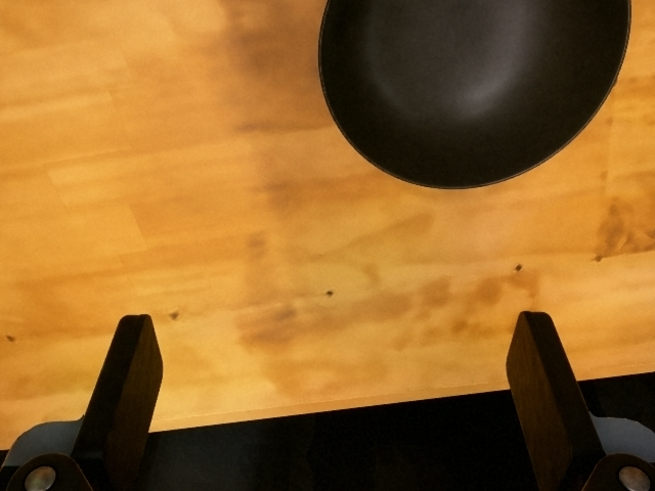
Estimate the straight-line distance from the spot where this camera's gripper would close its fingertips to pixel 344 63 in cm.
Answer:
25.7

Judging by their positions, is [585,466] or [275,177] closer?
[585,466]

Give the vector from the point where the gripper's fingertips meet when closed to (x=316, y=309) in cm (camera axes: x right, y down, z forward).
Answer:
(-1.1, 4.2, 37.7)

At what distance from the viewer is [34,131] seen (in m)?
0.43

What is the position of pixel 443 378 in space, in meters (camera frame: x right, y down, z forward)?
(0.112, 0.128, 0.583)

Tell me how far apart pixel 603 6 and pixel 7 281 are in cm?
48.7

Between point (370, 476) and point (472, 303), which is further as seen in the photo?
point (370, 476)

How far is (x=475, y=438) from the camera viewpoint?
0.61 meters

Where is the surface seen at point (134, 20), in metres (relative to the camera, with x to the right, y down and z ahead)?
(-0.124, -0.144, 0.389)

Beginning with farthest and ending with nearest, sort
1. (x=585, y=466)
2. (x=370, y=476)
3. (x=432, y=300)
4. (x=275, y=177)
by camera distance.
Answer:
(x=370, y=476) > (x=432, y=300) > (x=275, y=177) > (x=585, y=466)

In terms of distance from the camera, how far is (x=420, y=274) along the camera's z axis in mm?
510

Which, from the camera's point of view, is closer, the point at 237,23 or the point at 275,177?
the point at 237,23

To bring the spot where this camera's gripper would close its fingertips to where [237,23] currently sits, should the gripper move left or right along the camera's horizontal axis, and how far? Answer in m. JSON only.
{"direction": "left", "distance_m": 0.059}

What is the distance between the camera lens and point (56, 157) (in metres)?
0.45

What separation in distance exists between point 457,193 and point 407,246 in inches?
2.36

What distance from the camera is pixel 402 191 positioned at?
18.24 inches

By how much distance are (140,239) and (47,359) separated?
0.575 feet

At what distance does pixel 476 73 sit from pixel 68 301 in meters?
0.38

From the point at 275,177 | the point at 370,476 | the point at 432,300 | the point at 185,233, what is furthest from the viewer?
the point at 370,476

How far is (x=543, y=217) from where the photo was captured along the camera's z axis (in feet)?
1.56

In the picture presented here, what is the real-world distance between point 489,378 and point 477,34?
332mm

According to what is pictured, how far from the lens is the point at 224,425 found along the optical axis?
0.67 meters

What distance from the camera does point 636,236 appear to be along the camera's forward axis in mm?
488

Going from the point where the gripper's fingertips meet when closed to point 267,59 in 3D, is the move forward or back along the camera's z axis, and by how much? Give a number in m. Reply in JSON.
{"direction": "forward", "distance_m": 0.249}

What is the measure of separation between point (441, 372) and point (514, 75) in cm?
29.4

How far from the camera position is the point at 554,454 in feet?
0.39

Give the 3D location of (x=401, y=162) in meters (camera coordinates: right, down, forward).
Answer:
(0.048, -0.053, 0.389)
